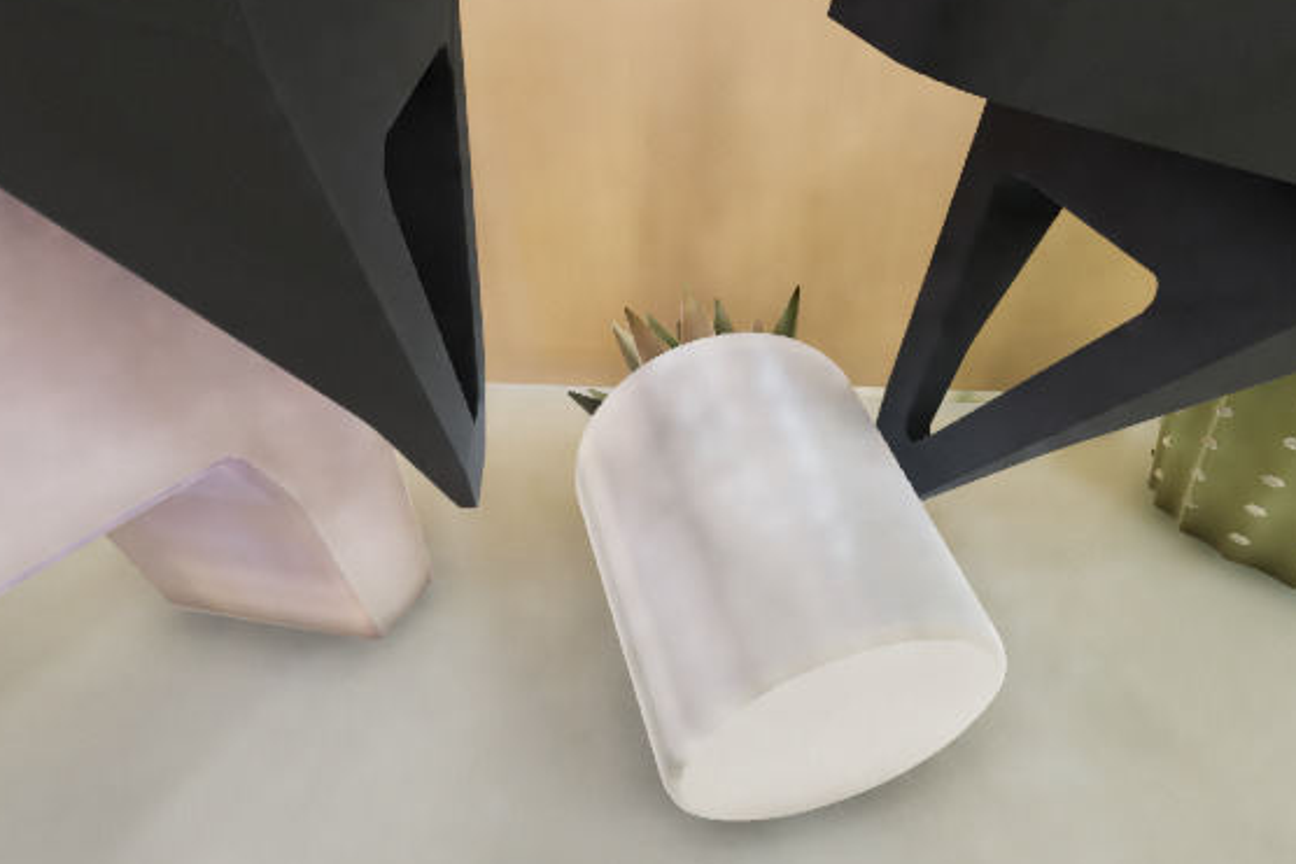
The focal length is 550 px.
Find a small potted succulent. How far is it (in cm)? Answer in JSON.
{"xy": [816, 571], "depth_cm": 6.3}
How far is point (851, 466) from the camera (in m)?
0.076
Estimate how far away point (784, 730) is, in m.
0.065
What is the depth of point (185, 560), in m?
0.101
